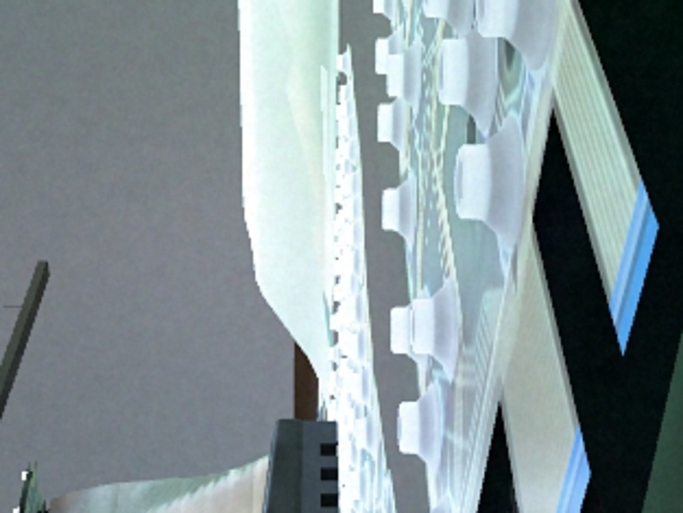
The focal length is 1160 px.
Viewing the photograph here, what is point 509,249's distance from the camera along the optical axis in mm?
109

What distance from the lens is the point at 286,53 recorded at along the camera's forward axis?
698 millimetres

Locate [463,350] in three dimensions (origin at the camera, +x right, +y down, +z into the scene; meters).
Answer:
(0.014, 0.011, 0.137)

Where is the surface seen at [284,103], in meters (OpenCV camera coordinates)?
(-0.035, -0.095, 0.720)

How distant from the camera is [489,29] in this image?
0.095 metres

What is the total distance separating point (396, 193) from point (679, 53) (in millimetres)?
68

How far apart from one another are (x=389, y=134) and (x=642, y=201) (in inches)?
5.82

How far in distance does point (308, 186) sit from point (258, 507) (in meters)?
0.347

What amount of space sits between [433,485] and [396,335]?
0.023 meters

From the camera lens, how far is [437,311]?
0.145 meters

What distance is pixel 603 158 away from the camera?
7.6cm

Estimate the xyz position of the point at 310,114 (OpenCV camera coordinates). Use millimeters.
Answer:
(-18, -84, 685)

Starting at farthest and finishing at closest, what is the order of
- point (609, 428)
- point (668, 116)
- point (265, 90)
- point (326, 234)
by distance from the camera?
1. point (265, 90)
2. point (326, 234)
3. point (609, 428)
4. point (668, 116)

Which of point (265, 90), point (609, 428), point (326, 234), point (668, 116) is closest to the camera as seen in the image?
point (668, 116)

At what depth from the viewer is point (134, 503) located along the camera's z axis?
0.956m

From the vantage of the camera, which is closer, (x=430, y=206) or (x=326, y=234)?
(x=430, y=206)

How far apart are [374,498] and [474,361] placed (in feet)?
0.519

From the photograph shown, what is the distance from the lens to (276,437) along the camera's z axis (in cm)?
13.2

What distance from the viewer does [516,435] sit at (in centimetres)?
10.5

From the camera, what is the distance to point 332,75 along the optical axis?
633mm

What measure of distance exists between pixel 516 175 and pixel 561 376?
0.023 metres

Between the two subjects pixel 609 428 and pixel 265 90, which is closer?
pixel 609 428
